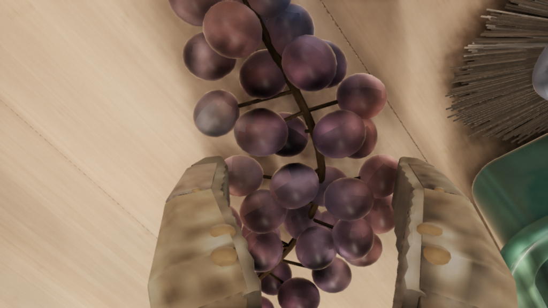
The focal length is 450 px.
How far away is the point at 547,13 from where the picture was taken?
0.580ft

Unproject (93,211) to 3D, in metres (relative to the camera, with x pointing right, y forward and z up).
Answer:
(-0.100, 0.251, -0.032)

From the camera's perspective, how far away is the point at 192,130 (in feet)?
0.743

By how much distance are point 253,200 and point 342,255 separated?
4.5 cm

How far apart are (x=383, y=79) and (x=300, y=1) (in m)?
0.054

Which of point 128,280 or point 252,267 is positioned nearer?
point 252,267

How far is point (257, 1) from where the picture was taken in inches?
5.80

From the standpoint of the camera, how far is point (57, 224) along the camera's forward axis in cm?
25.5

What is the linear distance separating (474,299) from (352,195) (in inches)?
2.84

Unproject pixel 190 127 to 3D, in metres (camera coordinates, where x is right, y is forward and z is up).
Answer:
(-0.042, 0.226, 0.013)

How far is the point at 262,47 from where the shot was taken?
0.206 m

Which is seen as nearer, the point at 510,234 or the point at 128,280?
the point at 510,234

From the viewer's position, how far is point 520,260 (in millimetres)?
173

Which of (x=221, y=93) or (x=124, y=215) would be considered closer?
(x=221, y=93)

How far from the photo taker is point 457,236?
4.83 inches

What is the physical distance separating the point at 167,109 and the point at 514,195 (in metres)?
0.166

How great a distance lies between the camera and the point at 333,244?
0.618ft
